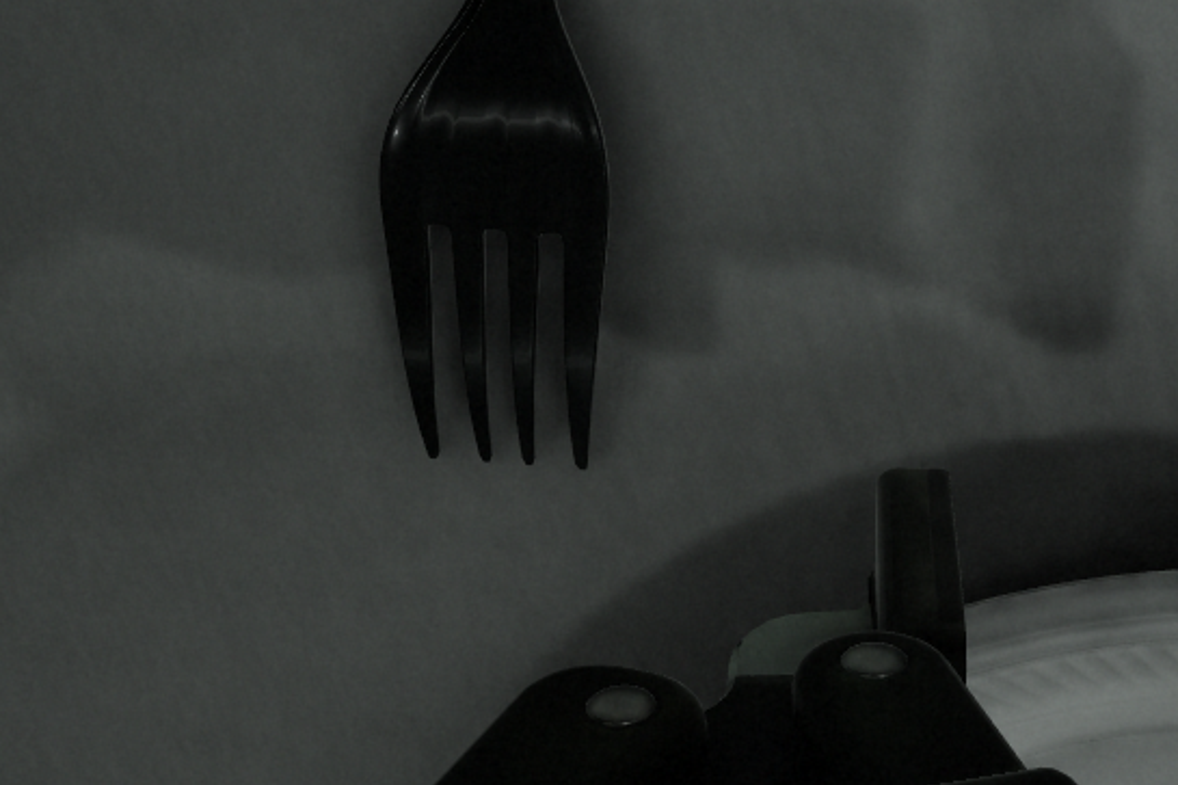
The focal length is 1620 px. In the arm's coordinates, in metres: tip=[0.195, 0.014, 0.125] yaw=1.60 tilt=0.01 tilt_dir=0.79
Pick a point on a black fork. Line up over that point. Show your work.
Black fork: at (519, 165)
Going straight down, the gripper lands at: (1098, 377)
Error right in the picture ≈ -0.072 m
Error up in the picture ≈ 0.032 m
Picture right, in the arm's axes = (cos(yaw), sin(yaw)) = (cos(1.60), sin(1.60)) = (-0.029, 1.000)
Picture up, in the arm's axes = (-sin(yaw), cos(yaw)) = (-1.000, -0.029)
Move = error right × picture right + error up × picture up = -0.072 × (-0.029, 1.000) + 0.032 × (-1.000, -0.029) = (-0.030, -0.073) m
New position = tip + move = (0.195, 0.014) + (-0.030, -0.073) = (0.165, -0.059) m
Distance to move = √((-0.030)² + (-0.073)²) = 0.079 m
Lined up before moving (within 0.02 m)? 0.079 ≥ 0.02, so no
